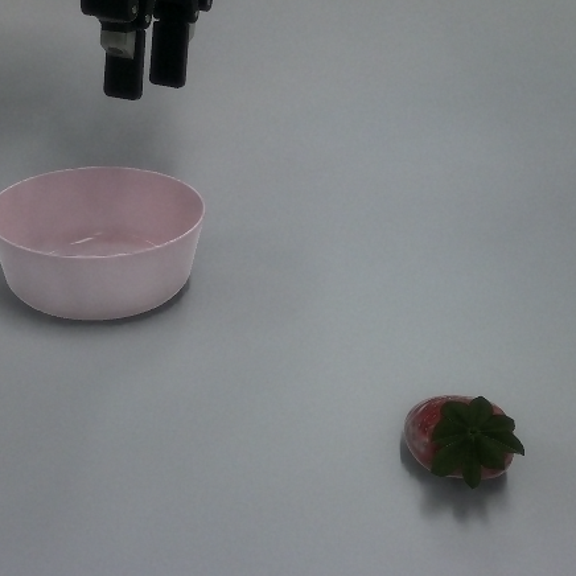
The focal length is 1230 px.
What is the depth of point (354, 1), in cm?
124.8
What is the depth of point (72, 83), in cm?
101.0
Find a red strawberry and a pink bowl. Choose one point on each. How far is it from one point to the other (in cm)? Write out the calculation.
Red strawberry: at (472, 423), depth ≈ 50.3 cm
Pink bowl: at (44, 233), depth ≈ 71.5 cm
Offset across the image ≈ 21.4 cm
Depth offset = 71.5 - 50.3 = 21.2 cm
Distance = sqrt(offset across the image^2 + depth offset^2) = sqrt(21.4^2 + 21.2^2) = 30.1 cm
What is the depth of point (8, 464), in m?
0.534
